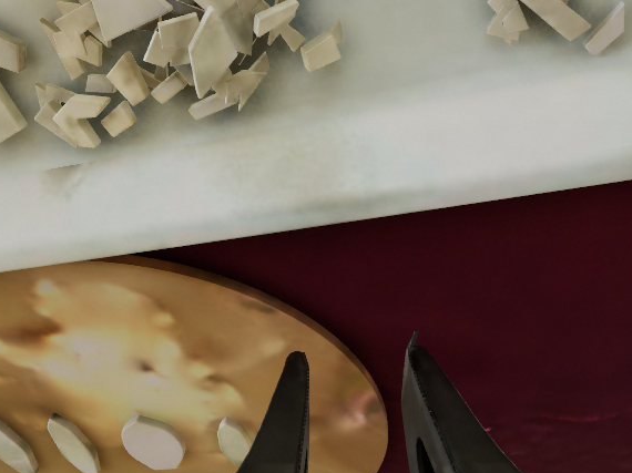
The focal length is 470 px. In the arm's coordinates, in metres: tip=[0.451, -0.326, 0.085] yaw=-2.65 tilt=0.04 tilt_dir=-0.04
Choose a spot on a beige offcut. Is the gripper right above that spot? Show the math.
Beige offcut: at (2, 53)
Where the gripper would land: (353, 248)
Offset right in the image ≈ -0.080 m
Offset up in the image ≈ 0.059 m
Image right, in the arm's axes = (cos(yaw), sin(yaw)) = (cos(-2.65), sin(-2.65)) = (-0.882, -0.472)
Image up, in the arm's axes = (-sin(yaw), cos(yaw)) = (0.472, -0.882)
Move = offset right × image right + offset up × image up = -0.080 × (-0.882, -0.472) + 0.059 × (0.472, -0.882) = (0.098, -0.014) m
Goal = tip + move = (0.451, -0.326) + (0.098, -0.014) = (0.549, -0.340) m
Length of the move = √(0.098² + (-0.014)²) = 0.099 m
Lined up (within 0.02 m)? 0.099 ≥ 0.02, so no
